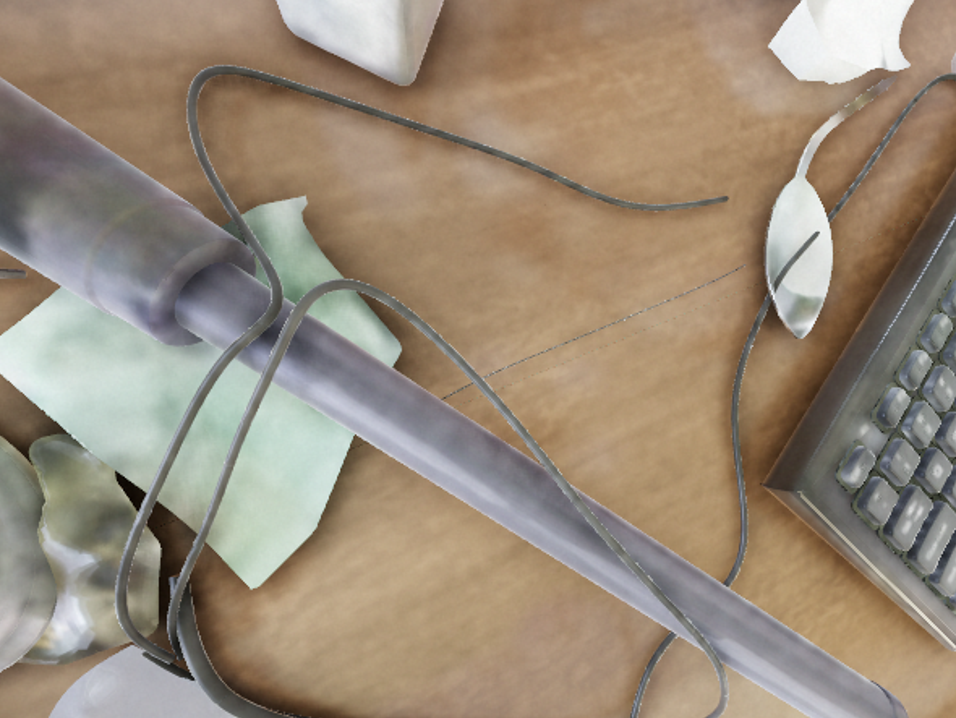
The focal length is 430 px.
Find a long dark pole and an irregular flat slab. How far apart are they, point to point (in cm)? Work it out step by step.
Long dark pole: at (28, 200), depth ≈ 8.6 cm
Irregular flat slab: at (78, 540), depth ≈ 11.9 cm
Difference in the image plane ≈ 8.0 cm
Depth difference = 11.9 - 8.6 = 3.3 cm
Distance = √(difference in the image plane² + depth difference²) = √(8.0² + 3.3²) = 8.7 cm
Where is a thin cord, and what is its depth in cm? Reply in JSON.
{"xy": [610, 540], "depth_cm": 10.8}
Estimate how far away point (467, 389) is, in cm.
15.4
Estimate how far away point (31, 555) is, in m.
0.117
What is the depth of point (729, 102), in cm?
18.2
